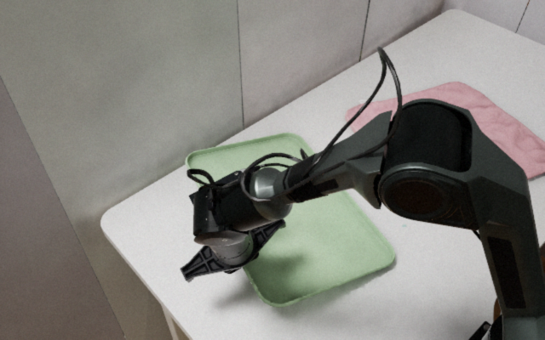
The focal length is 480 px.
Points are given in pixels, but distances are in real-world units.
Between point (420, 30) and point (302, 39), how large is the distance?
47.8cm

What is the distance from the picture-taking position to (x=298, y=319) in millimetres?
756

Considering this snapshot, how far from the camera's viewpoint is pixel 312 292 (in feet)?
2.42

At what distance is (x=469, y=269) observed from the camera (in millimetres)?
819

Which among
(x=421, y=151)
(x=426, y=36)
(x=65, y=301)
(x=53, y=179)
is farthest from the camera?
(x=426, y=36)

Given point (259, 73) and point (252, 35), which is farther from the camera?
point (259, 73)

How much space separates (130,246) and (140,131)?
20.8 cm

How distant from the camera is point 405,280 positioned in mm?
804

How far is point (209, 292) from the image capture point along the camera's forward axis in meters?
0.79

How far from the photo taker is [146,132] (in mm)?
882

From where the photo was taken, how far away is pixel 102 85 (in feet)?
2.50

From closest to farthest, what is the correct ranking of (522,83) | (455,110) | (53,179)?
(455,110), (53,179), (522,83)

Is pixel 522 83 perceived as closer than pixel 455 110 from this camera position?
No

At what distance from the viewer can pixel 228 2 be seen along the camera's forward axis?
0.84 m

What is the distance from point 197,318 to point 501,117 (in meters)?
0.79

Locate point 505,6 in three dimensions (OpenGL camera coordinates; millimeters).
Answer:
(649, 457, -1336)

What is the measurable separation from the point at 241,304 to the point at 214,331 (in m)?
0.06

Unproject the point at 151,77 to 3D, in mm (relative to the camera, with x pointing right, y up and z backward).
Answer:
(-207, 158, -818)

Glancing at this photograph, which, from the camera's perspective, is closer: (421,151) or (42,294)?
(421,151)

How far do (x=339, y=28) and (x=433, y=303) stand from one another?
0.65 meters

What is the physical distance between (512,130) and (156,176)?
29.84 inches

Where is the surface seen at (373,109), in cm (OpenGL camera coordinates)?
(22.9, 13.8, -108.9)

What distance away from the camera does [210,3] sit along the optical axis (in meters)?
0.82
